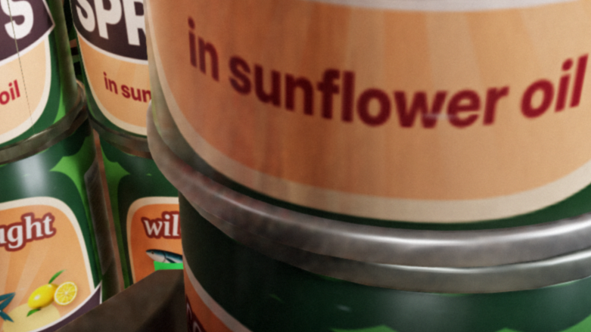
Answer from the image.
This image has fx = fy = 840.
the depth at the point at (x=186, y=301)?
3.7 inches.
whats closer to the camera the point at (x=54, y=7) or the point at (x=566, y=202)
The point at (x=566, y=202).
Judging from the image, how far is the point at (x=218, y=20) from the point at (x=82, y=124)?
5.7 inches.
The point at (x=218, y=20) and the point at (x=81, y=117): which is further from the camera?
The point at (x=81, y=117).
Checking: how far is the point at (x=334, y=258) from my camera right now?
2.7 inches.
